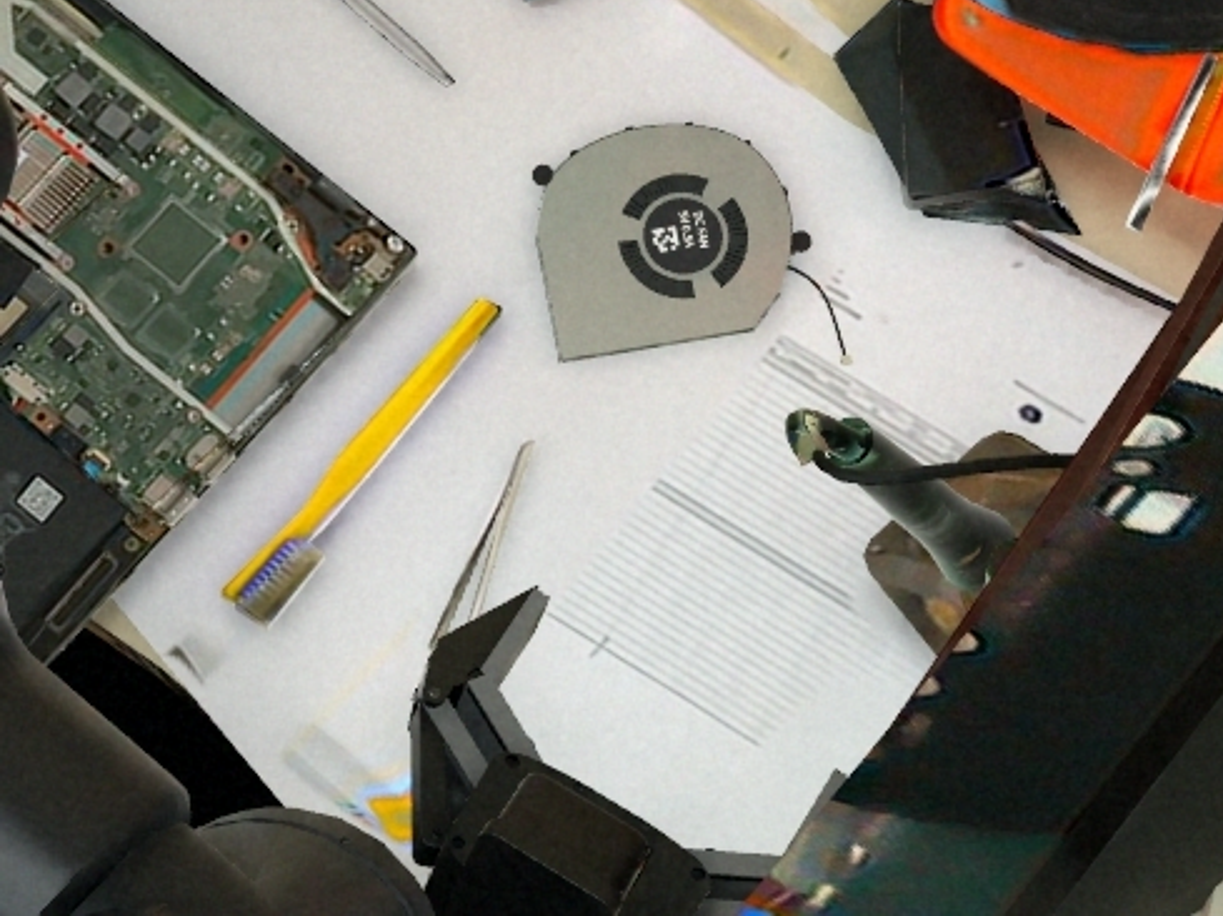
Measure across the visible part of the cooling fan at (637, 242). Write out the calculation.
Physical span ≈ 9.8 cm
Edge pixels: (535, 241), (812, 244)
Span in pixels = √((812 − 535)² + (244 − 241)²) = 277 px
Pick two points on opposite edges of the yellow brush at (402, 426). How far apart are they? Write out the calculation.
Physical span ≈ 13.9 cm
Edge pixels: (242, 613), (502, 310)
Span in pixels = √((502 − 242)² + (613 − 310)²) = 399 px
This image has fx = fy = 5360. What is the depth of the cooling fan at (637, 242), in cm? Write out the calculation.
Distance from the camera = focal length × physical span / span in pixels = 5360 × 9.8 / 277 = 189.6 cm
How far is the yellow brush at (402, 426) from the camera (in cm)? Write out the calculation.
Distance from the camera = focal length × physical span / span in pixels = 5360 × 13.9 / 399 = 186.7 cm
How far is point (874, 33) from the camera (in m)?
1.899
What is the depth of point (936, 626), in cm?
181.7
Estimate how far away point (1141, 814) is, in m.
1.726
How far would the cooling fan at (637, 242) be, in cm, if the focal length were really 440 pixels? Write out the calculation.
Distance from the camera = focal length × physical span / span in pixels = 440 × 9.8 / 277 = 15.6 cm
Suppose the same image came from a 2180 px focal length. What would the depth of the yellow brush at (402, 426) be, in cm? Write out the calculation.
Distance from the camera = focal length × physical span / span in pixels = 2180 × 13.9 / 399 = 75.9 cm
